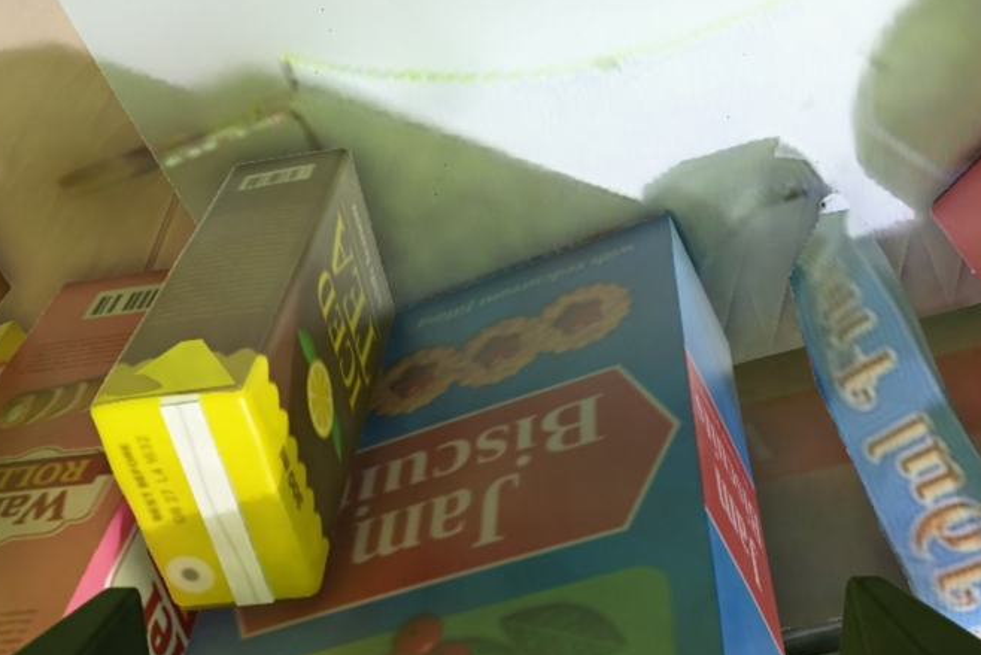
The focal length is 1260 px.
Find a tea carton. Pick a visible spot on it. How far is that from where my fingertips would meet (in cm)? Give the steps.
Where the fingertips would meet: at (493, 638), depth ≈ 11.2 cm
Tea carton: at (282, 254), depth ≈ 32.8 cm
Forward = object depth − fingertip depth = 32.8 − 11.2 = 21.6 cm
Right of the fingertips ≈ -4.8 cm
Down from the fingertips ≈ -2.6 cm
Straight-line distance = √(forward² + right² + down²) = √(21.6² + (-4.8)² + (-2.6)²) = 22.3 cm
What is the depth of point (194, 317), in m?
0.308
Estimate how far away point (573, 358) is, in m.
0.342
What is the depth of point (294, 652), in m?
0.294
